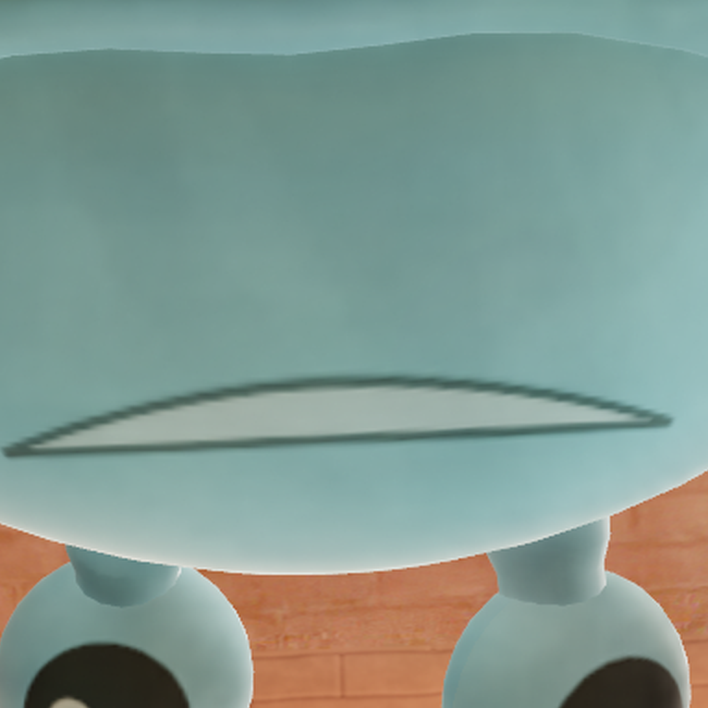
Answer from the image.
1. What is the distance between the camera and the spot at (178, 100)?
Maybe 6.4 centimeters.
2. Find the distance between the spot at (178, 100) and the spot at (420, 141).
Just about 1.4 centimeters.
3. What is the depth value of the spot at (420, 141)?
6.5 centimeters from the camera.
